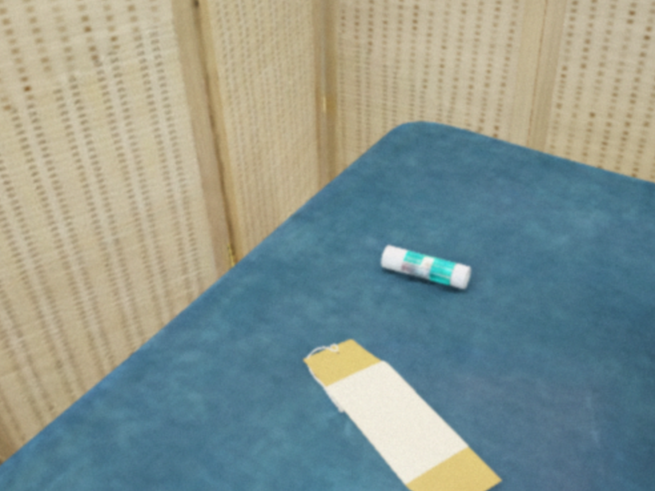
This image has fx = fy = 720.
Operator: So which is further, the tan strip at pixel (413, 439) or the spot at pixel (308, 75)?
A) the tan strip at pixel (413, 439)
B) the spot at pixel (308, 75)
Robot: B)
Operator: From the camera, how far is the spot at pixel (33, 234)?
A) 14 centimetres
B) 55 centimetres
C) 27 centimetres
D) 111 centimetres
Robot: D)
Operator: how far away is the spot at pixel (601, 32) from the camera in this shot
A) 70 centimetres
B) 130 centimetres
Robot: B)
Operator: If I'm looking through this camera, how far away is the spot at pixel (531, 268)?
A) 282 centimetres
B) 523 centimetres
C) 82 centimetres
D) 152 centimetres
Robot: C)
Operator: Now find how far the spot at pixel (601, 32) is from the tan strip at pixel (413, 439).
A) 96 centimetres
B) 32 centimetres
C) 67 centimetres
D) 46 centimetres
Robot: A)
